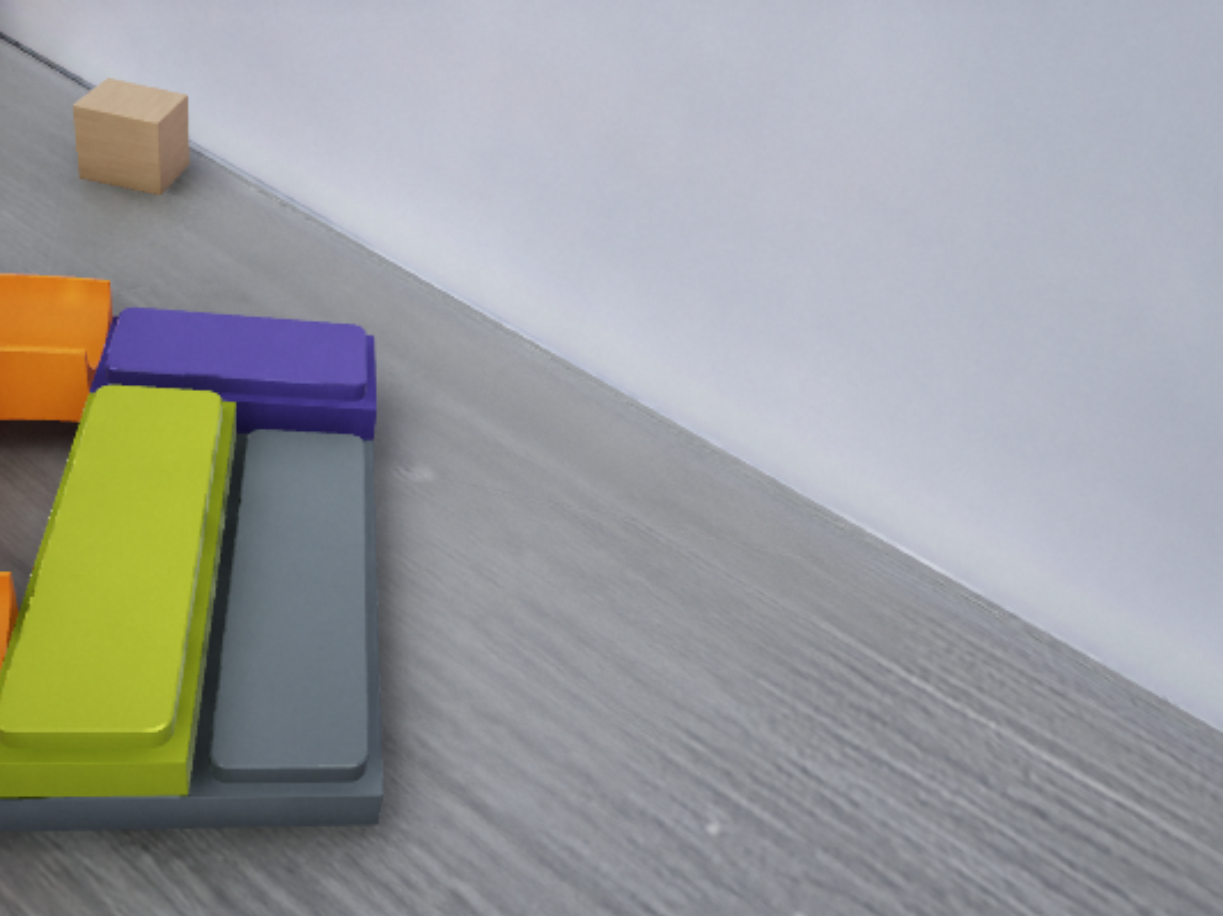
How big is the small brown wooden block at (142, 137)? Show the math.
True size: about 3.8 cm
Opposite edges: (73, 124), (189, 147)
Size in pixels = sqrt((189 - 73)^2 + (147 - 124)^2) = 118 px
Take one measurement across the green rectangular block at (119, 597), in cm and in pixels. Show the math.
True size: about 3.3 cm
Opposite edges: (28, 585), (213, 610)
Size in pixels = sqrt((213 - 28)^2 + (610 - 585)^2) = 187 px
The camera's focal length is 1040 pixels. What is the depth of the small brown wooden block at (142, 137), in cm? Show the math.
Distance = focal length * true size / size in pixels = 1040 * 3.8 / 118 = 33.5 cm
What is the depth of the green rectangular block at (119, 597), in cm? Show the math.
Distance = focal length * true size / size in pixels = 1040 * 3.3 / 187 = 18.4 cm
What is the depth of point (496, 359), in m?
0.307
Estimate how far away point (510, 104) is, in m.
0.329
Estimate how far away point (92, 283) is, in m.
0.249
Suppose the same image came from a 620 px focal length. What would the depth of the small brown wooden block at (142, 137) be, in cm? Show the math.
Distance = focal length * true size / size in pixels = 620 * 3.8 / 118 = 20.0 cm
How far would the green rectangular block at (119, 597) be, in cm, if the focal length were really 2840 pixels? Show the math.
Distance = focal length * true size / size in pixels = 2840 * 3.3 / 187 = 50.1 cm
